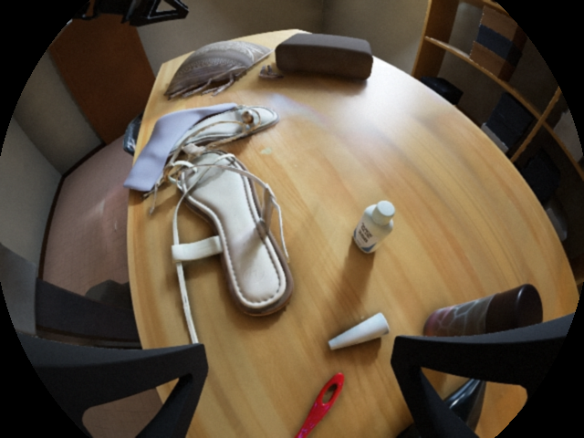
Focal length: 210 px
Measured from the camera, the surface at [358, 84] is 41.0 cm away.
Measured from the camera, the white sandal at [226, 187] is 24.7 cm away.
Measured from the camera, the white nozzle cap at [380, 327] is 15.6 cm away.
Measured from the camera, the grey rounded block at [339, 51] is 36.2 cm away.
